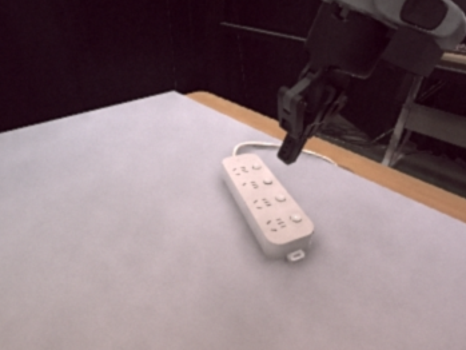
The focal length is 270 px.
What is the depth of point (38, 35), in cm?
142.9
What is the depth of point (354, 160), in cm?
58.4
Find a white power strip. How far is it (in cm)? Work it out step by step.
Position in the image: (269, 211)
Edges: (245, 219), (289, 194)
Apparent span = sqrt((289 - 245)^2 + (219 - 194)^2) = 51 px
True span ≈ 7.3 cm
Distance = focal length * true span / apparent span = 270 * 7.3 / 51 = 38.6 cm
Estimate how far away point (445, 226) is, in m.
0.40
